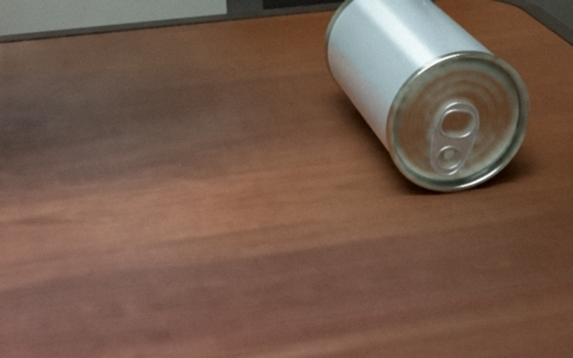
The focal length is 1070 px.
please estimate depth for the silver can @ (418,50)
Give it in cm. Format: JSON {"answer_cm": 38.0}
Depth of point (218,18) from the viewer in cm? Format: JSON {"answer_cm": 57.3}
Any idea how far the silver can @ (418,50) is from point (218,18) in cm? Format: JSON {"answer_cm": 21.4}
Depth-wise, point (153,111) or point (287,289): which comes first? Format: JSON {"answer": "point (287,289)"}
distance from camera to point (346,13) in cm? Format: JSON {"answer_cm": 43.7}
